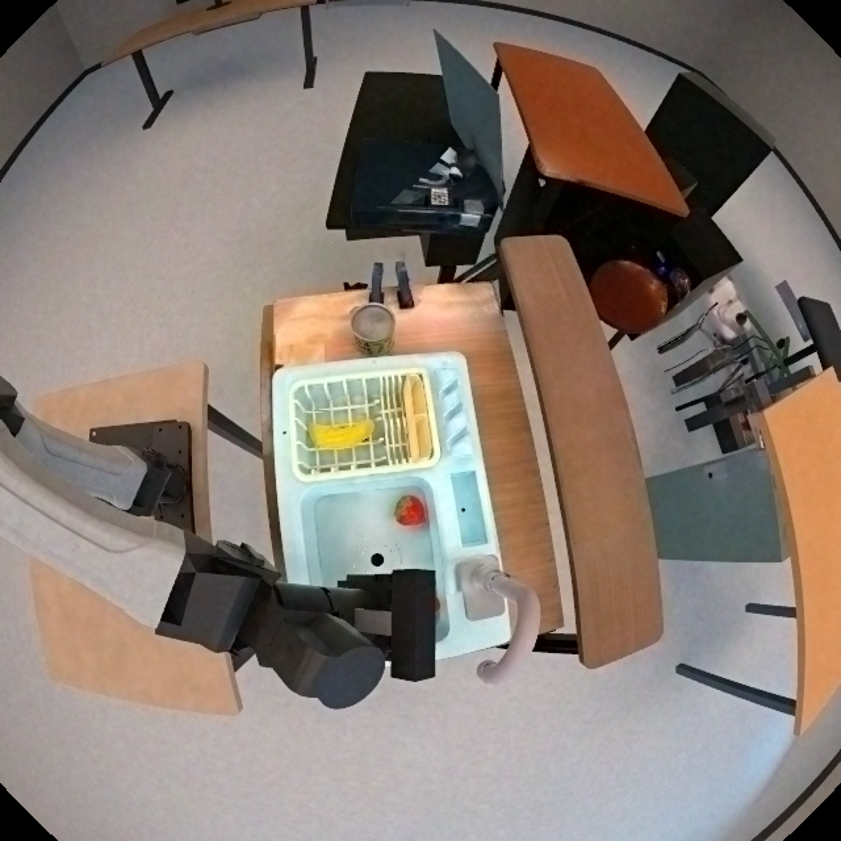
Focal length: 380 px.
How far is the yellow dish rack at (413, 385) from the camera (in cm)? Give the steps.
Physical size ≈ 18.1 cm
Opposite edges: (289, 432), (434, 415)
Size in pixels = sqrt((434 - 289)^2 + (432 - 415)^2) = 146 px
Distance = focal length * physical size / size in pixels = 380 * 18.1 / 146 = 47.1 cm
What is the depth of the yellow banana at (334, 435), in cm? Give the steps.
Physical size ≈ 7.9 cm
Opposite edges: (311, 437), (371, 433)
Size in pixels = sqrt((371 - 311)^2 + (437 - 433)^2) = 60 px
Distance = focal length * physical size / size in pixels = 380 * 7.9 / 60 = 50.0 cm
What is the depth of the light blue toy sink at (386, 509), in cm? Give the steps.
Physical size ≈ 25.8 cm
Opposite edges: (280, 524), (489, 495)
Size in pixels = sqrt((489 - 280)^2 + (524 - 495)^2) = 211 px
Distance = focal length * physical size / size in pixels = 380 * 25.8 / 211 = 46.5 cm
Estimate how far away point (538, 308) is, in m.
0.52
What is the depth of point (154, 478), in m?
0.39
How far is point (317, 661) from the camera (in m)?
0.20
